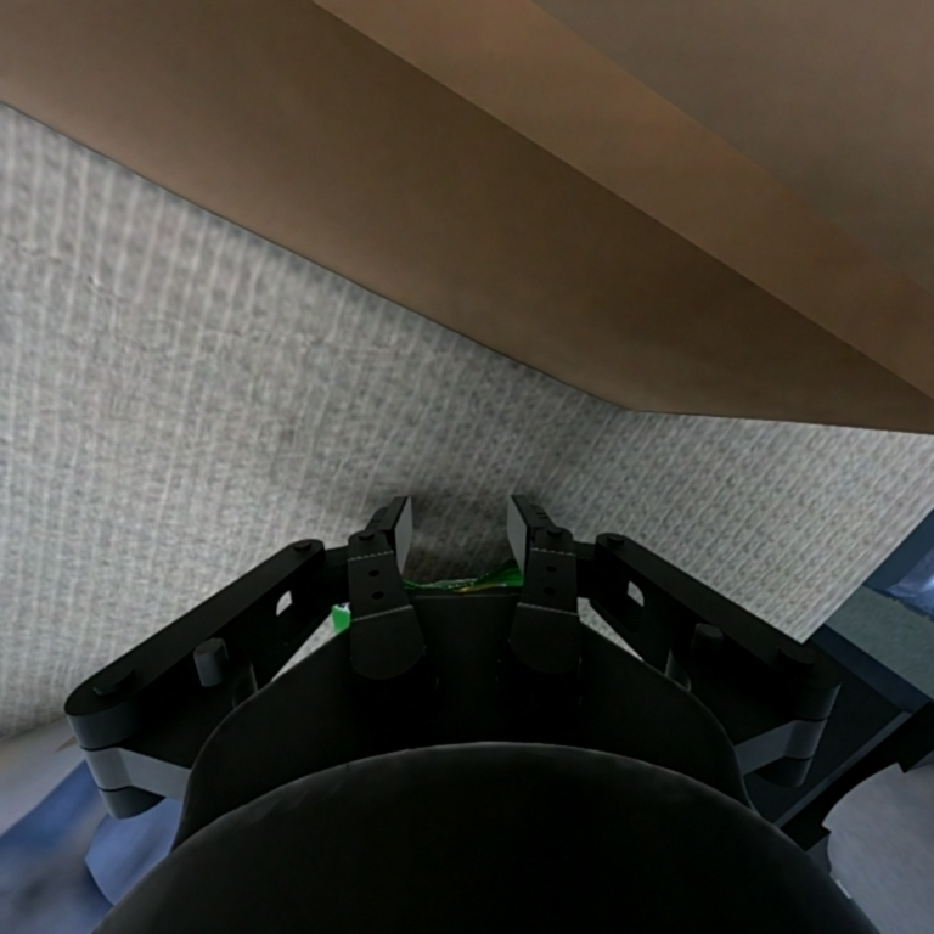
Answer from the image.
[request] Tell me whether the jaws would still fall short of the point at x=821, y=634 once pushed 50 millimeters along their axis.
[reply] yes
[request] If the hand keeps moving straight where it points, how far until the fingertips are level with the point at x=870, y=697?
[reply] 40 millimeters
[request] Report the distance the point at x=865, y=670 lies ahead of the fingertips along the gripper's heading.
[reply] 72 millimeters
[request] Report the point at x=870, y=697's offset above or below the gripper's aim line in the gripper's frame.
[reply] down by 169 millimeters
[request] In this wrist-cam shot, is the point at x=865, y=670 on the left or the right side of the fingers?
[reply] right
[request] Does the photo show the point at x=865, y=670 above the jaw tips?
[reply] no
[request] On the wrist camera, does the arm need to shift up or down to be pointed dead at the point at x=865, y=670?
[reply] down
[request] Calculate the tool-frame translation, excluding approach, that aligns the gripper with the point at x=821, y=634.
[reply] right by 363 millimeters; down by 187 millimeters
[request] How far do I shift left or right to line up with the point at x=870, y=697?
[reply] right by 307 millimeters
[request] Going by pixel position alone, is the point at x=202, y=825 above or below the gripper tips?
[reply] below
